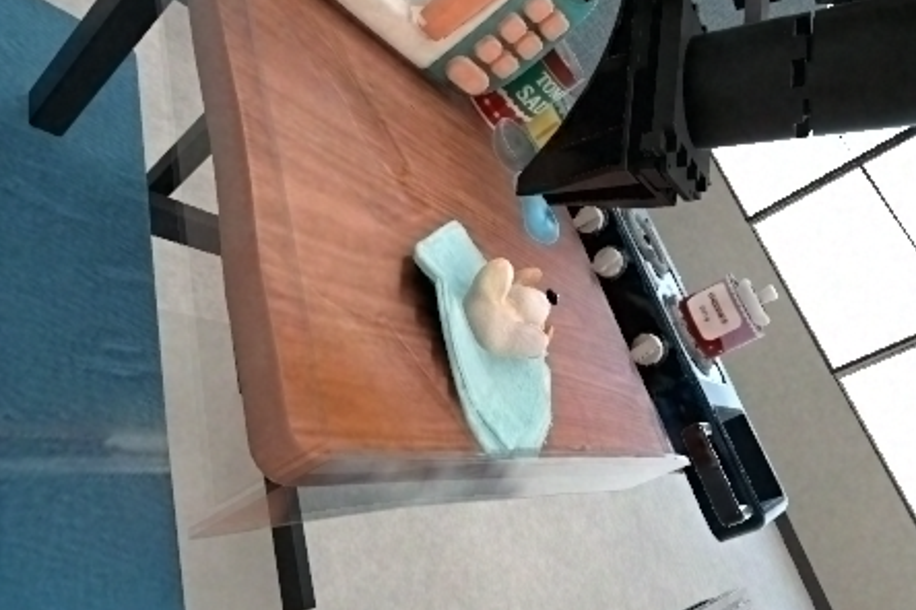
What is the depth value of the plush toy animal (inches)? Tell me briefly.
Estimated at 11.3 inches.

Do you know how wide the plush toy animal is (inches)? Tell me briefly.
Best guess: 1.7 inches.

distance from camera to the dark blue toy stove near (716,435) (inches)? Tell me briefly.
19.5 inches or so.

